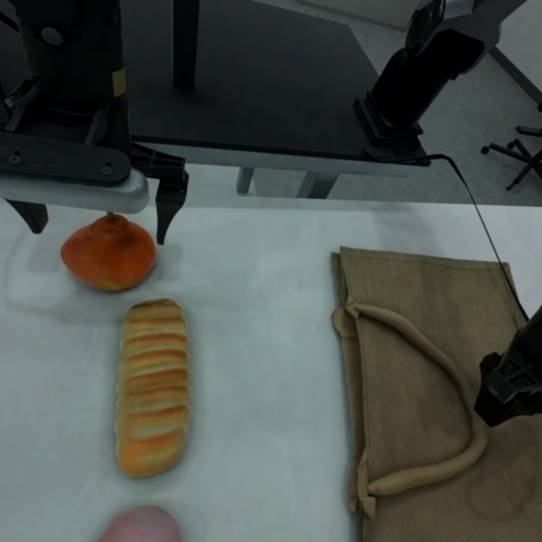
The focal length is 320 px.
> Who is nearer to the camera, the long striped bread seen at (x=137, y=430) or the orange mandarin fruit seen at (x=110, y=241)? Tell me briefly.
The long striped bread, I think.
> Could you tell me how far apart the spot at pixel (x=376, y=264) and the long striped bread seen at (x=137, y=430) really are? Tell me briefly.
Best guess: 339mm.
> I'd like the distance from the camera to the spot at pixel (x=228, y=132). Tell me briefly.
Looks like 439mm.
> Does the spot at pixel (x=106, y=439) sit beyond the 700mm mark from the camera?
No
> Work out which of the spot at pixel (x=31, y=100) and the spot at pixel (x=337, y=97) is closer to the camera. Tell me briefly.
Looks like the spot at pixel (x=31, y=100).
